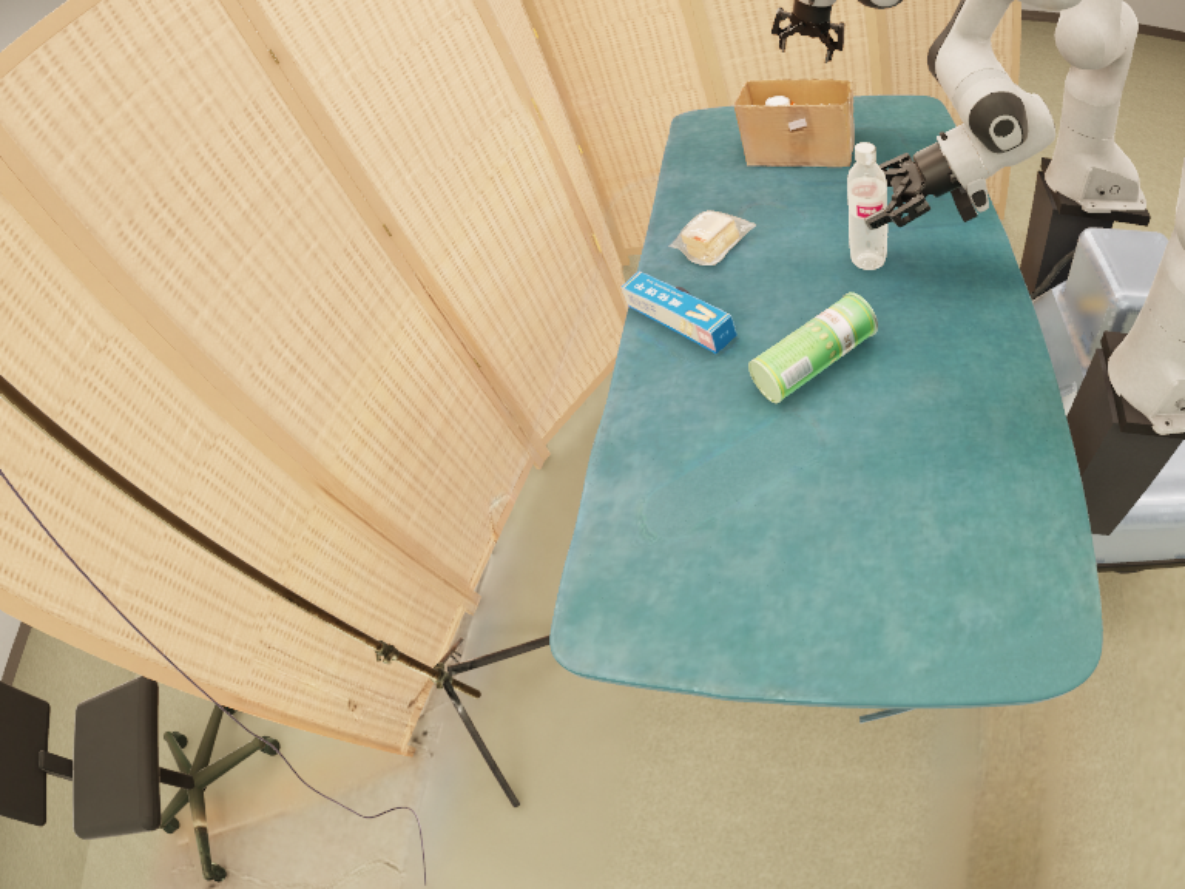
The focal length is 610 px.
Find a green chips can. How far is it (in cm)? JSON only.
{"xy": [792, 369], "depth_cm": 79.2}
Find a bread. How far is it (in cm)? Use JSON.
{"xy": [716, 238], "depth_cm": 102.3}
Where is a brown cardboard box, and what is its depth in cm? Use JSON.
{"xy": [830, 121], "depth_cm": 102.3}
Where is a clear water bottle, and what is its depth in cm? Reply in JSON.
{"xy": [860, 176], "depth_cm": 79.1}
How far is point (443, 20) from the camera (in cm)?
105.5
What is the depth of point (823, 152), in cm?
108.9
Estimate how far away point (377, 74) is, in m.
1.021
